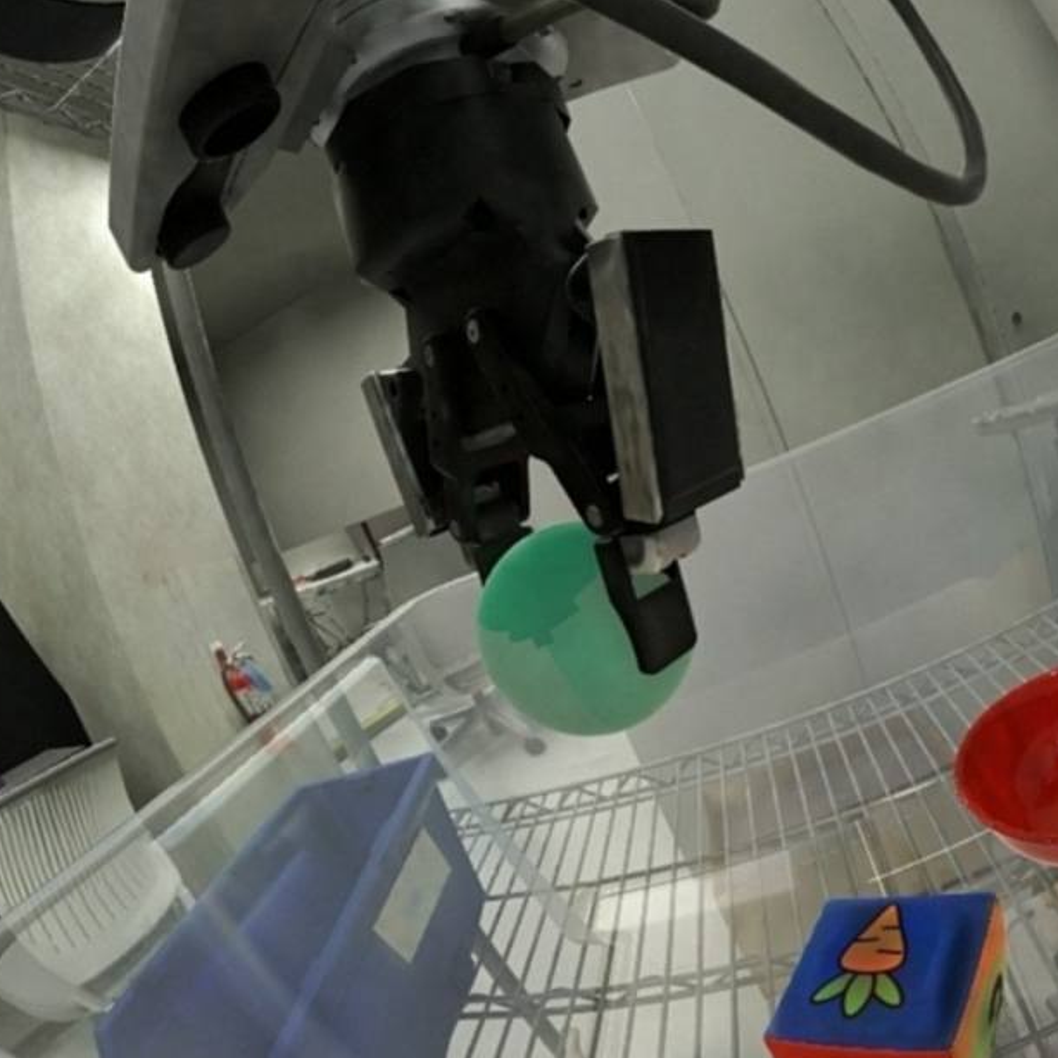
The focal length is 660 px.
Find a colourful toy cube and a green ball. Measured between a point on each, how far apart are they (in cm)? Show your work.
Colourful toy cube: at (877, 976), depth ≈ 16.9 cm
Green ball: at (547, 667), depth ≈ 15.9 cm
Gap in the image plane ≈ 18.4 cm
Depth gap = 16.9 - 15.9 = 1.0 cm
Total distance = √(gap in the image plane² + depth gap²) = √(18.4² + 1.0²) = 18.4 cm
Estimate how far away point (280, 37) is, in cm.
10.7
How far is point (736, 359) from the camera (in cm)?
112.8
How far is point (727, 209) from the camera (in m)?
1.11
